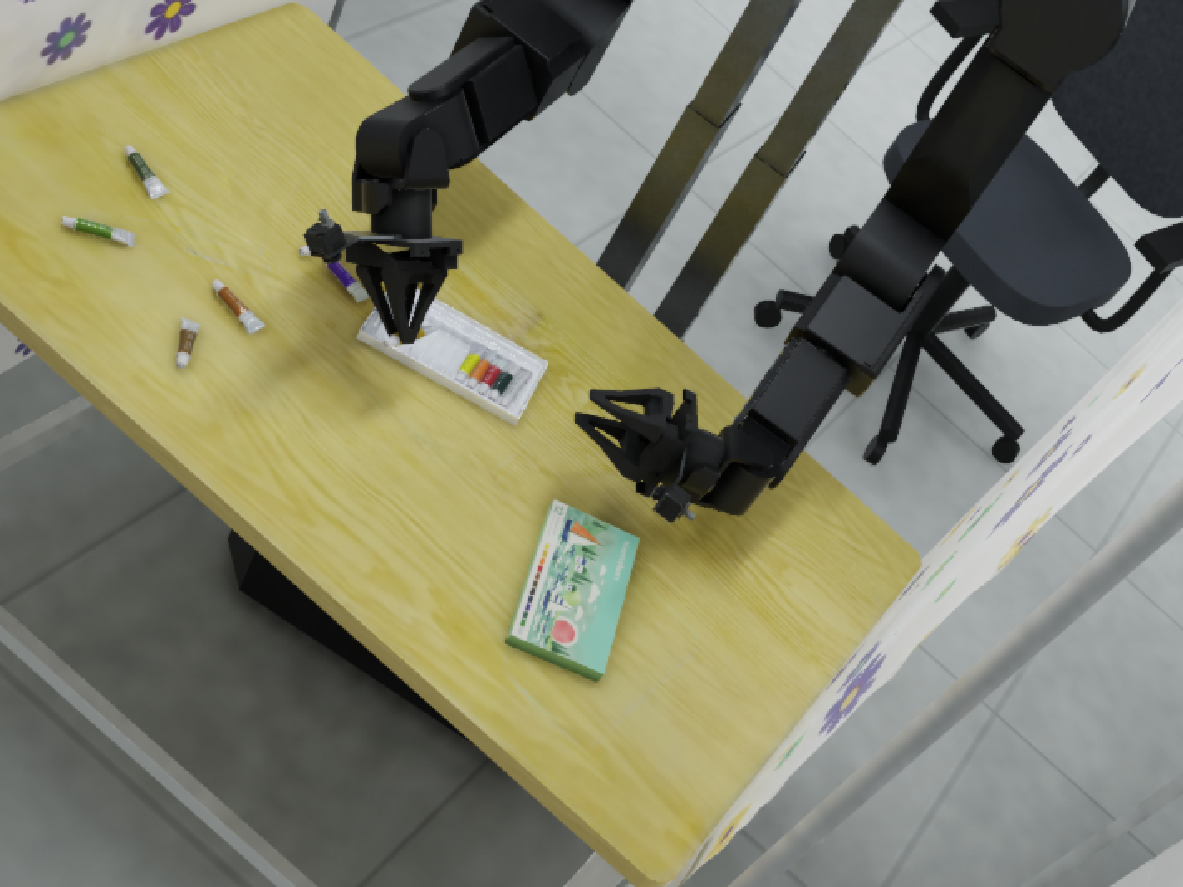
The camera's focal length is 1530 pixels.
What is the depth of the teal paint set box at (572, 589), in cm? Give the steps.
Physical size ≈ 10.2 cm
Edge pixels: (525, 574), (622, 606)
Apparent size = √((622 - 525)² + (606 - 574)²) = 102 px
Distance from the camera = focal length × physical size / apparent size = 1530 × 10.2 / 102 = 153.0 cm
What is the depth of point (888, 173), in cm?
286.4
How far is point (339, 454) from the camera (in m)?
1.479
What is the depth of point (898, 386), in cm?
307.3
